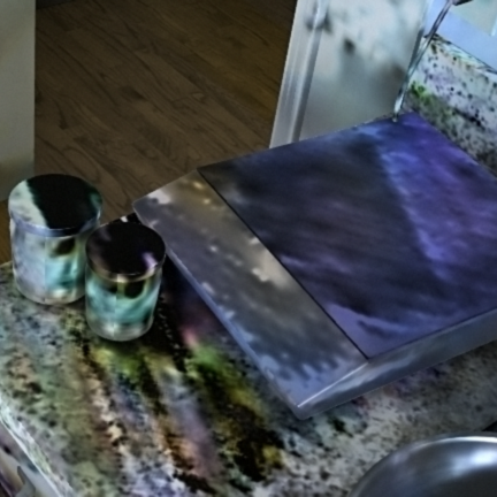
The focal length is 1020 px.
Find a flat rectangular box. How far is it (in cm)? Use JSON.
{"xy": [333, 261], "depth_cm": 94.2}
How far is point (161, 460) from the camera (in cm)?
82.1
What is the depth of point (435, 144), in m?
1.111
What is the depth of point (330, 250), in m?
0.954
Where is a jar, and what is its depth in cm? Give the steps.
Position in the image: (56, 213)
Endpoints: (55, 174), (55, 304)
Size in the image = 304 - 174 = 130 px
True size ≈ 11.9 cm
Distance from the camera = focal length * true size / size in the image = 1020 * 11.9 / 130 = 93.4 cm
